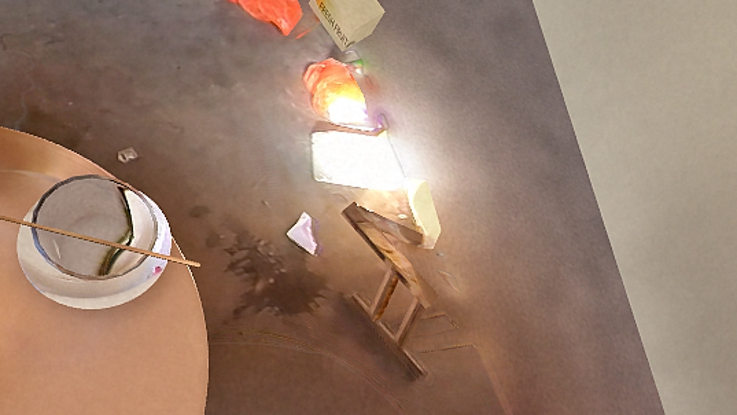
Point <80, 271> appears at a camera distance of 56.4 cm.
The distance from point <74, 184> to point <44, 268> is 10.5 cm.
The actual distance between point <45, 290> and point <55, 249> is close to 5.6 cm.
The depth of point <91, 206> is 58.4 cm.
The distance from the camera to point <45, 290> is 51.5 cm.
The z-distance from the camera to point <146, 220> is 57.6 cm.
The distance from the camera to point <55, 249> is 54.9 cm.
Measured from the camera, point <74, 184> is 54.4 cm away.
